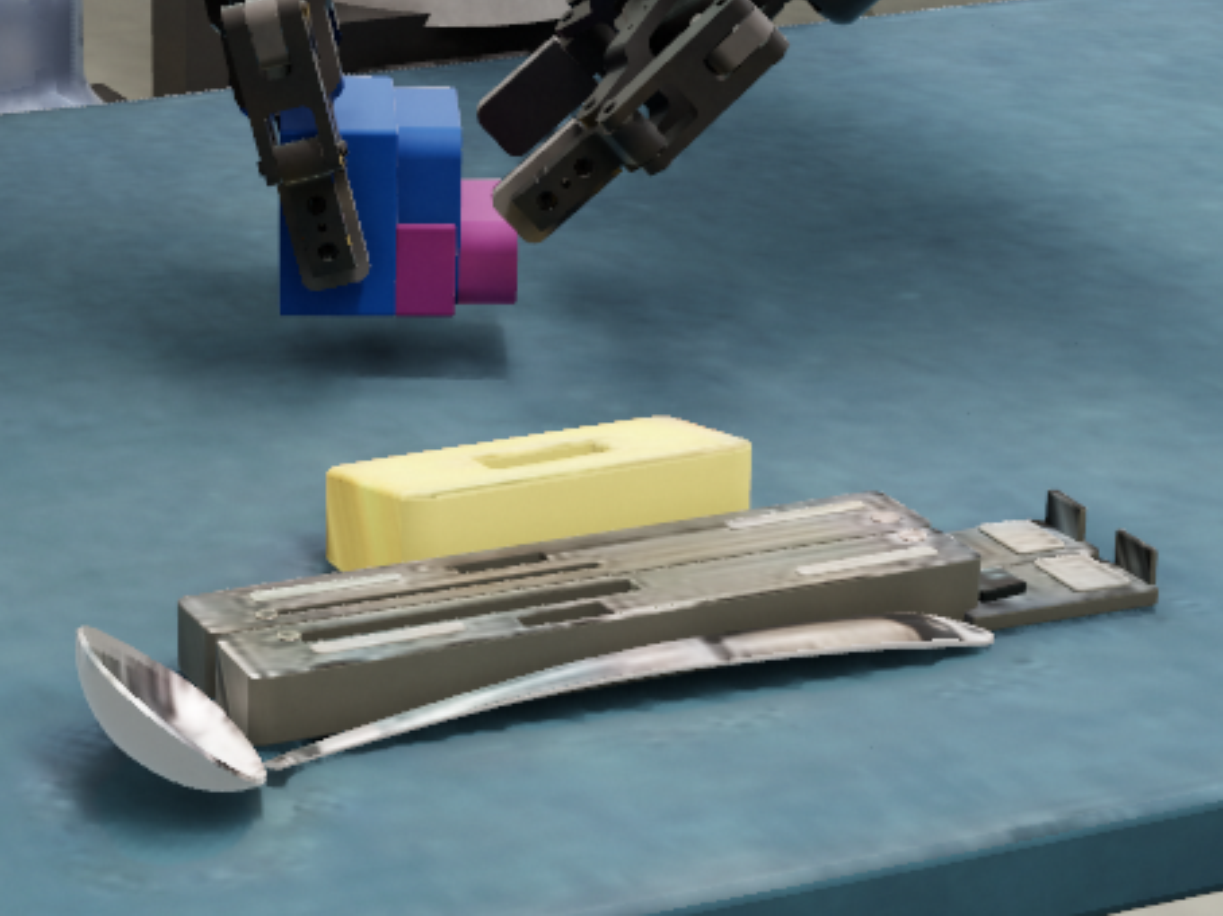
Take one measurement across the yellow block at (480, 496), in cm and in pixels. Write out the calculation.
Actual size ≈ 12.4 cm
Edges: (326, 520), (751, 455)
Size in pixels = √((751 - 326)² + (520 - 455)²) = 430 px
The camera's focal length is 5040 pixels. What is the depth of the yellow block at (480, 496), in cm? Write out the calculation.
Distance from the camera = focal length × actual size / size in pixels = 5040 × 12.4 / 430 = 145.3 cm
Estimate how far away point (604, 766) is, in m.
1.331
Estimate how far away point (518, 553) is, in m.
1.415
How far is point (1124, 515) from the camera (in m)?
1.511
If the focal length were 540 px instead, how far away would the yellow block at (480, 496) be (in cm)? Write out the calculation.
Distance from the camera = focal length × actual size / size in pixels = 540 × 12.4 / 430 = 15.6 cm
